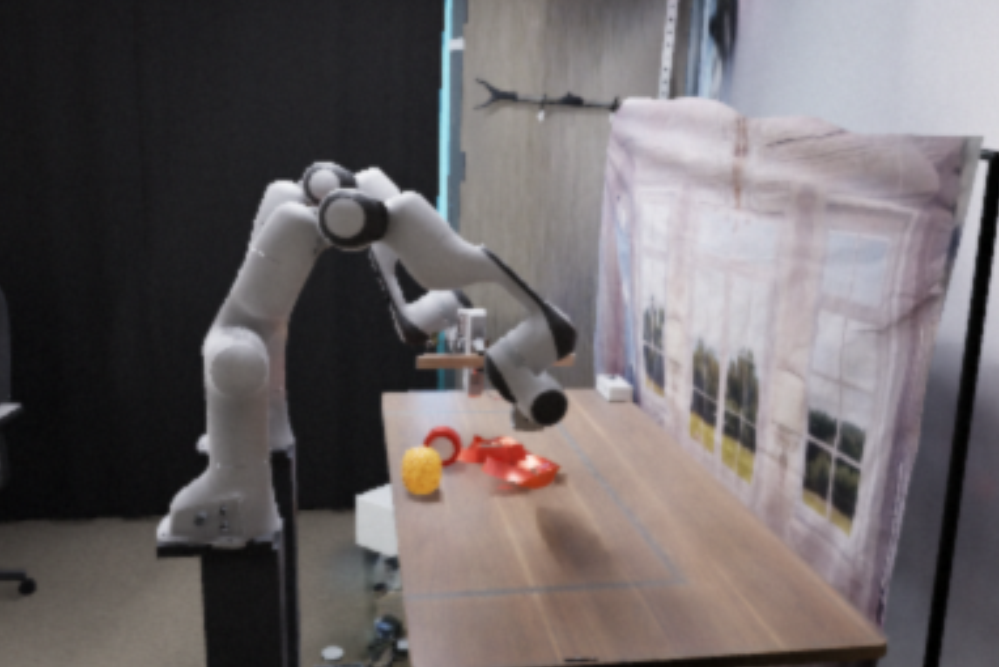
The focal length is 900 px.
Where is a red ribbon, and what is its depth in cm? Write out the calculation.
Position in the image: (495, 459)
Opposite edges: (423, 439), (556, 471)
Apparent span = sqrt((556 - 423)**2 + (471 - 439)**2) = 137 px
Real span ~ 31.8 cm
Distance = focal length * real span / apparent span = 900 * 31.8 / 137 = 208.9 cm
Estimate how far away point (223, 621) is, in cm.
169.1
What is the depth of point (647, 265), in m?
2.443
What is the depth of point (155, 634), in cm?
299.2
